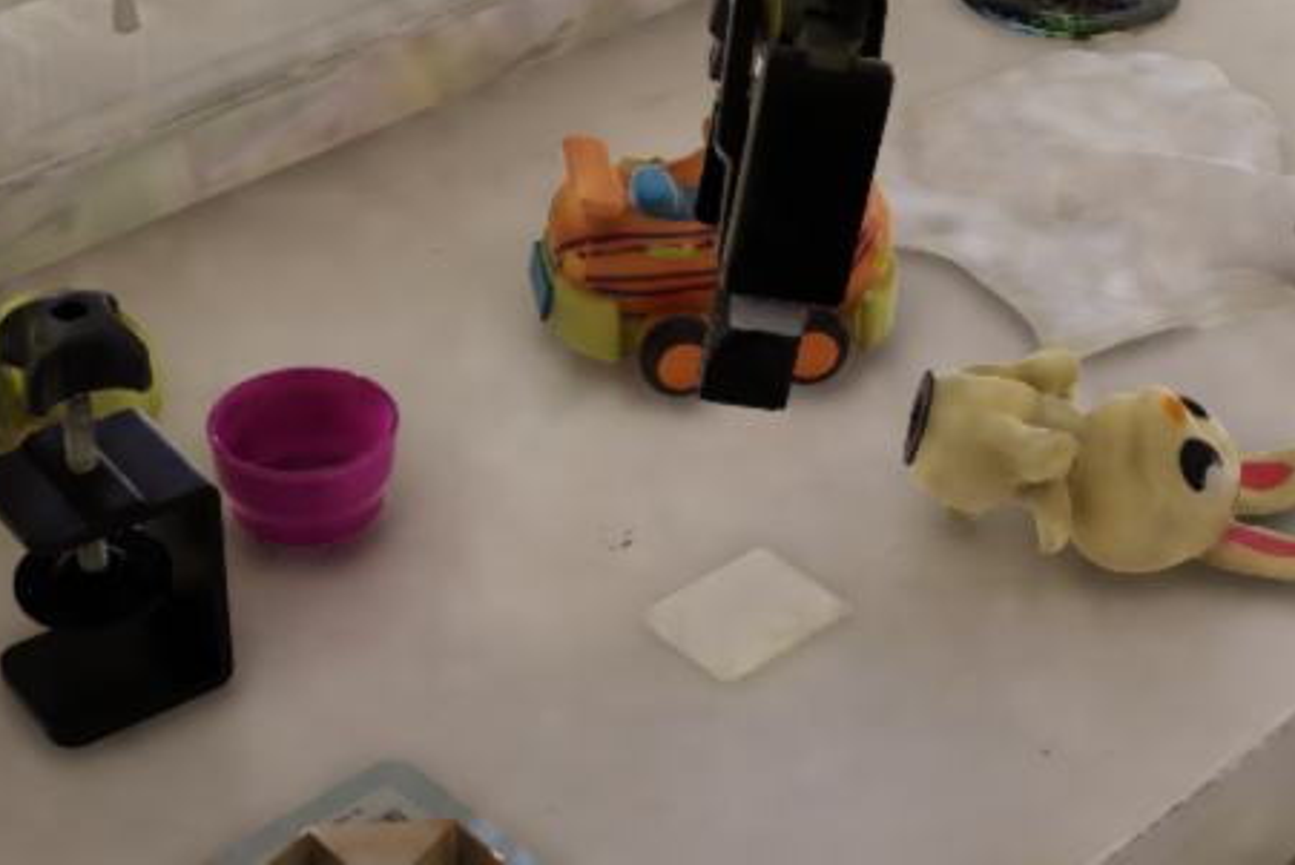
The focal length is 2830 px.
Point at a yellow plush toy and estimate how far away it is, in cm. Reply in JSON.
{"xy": [1141, 507], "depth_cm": 82.7}
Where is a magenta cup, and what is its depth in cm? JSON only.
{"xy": [314, 481], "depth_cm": 83.1}
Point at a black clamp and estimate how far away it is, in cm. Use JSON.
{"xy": [119, 662], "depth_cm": 80.1}
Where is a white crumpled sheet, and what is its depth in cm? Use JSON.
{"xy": [1141, 156], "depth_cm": 102.5}
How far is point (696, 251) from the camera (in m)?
0.923
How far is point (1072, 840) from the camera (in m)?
0.750
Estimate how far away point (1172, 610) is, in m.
0.834
